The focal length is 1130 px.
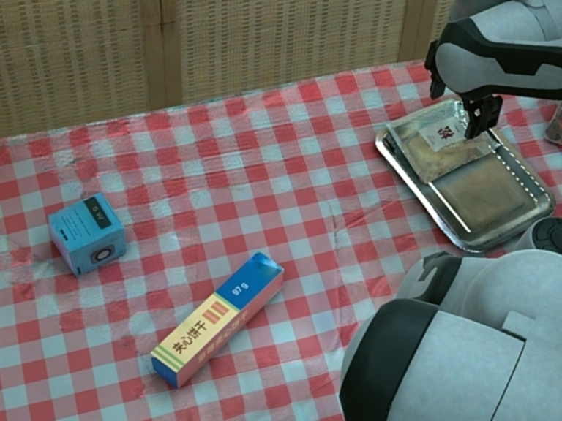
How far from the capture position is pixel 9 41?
6.449ft

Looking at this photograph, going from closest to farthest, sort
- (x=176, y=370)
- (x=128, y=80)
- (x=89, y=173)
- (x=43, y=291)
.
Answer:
(x=176, y=370) < (x=43, y=291) < (x=89, y=173) < (x=128, y=80)

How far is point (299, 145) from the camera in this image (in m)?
1.724

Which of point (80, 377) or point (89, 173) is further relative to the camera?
point (89, 173)

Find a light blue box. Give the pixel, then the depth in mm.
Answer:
[85,248], 1533 mm

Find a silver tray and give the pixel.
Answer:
(508, 199)

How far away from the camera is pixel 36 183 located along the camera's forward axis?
5.445 ft

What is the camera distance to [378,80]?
5.920 feet

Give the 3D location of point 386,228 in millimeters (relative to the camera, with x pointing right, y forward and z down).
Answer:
(153, 1649, 26)

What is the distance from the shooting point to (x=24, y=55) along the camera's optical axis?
6.582 ft

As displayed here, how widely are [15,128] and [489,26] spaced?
111.9cm

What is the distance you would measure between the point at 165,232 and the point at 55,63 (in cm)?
56.8

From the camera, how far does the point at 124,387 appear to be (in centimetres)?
148.8

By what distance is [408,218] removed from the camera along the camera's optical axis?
1661mm

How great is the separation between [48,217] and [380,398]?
885mm

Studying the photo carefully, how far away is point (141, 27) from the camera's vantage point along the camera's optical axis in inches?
79.95

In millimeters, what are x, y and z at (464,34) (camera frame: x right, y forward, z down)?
(216, 1330, -207)

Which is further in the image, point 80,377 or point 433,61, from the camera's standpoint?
point 433,61

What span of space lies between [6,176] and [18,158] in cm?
3.6
